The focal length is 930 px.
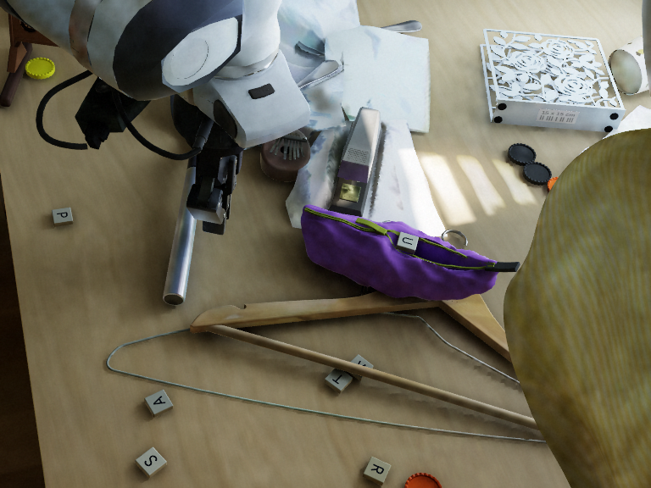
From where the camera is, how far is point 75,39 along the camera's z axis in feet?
2.062

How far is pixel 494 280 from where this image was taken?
2.893ft

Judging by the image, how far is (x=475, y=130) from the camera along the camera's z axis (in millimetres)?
1106

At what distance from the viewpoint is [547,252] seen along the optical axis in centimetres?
44.3

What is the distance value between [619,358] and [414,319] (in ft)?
1.774

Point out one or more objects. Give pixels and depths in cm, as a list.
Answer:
- brown coat hanger (377, 301): 90.6 cm
- yellow disc (39, 66): 108.5 cm
- flat napkin (378, 65): 114.0 cm
- purple pencil case (321, 232): 92.5 cm
- white square panel (559, 113): 110.3 cm

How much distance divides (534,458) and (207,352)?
312mm

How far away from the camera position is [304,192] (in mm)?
995

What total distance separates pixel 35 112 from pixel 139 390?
1.266 ft

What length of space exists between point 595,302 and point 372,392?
1.553 ft

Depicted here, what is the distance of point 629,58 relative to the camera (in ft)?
3.778

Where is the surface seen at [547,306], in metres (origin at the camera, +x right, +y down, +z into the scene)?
(0.105, 0.030, 0.442)

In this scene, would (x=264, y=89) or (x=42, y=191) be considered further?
(x=42, y=191)

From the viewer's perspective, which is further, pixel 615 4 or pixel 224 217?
pixel 615 4

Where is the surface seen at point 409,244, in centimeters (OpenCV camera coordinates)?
(8.2, 0.0, 90.5)

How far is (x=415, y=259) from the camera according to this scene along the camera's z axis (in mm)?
896

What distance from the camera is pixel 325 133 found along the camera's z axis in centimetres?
105.4

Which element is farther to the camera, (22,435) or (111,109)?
(22,435)
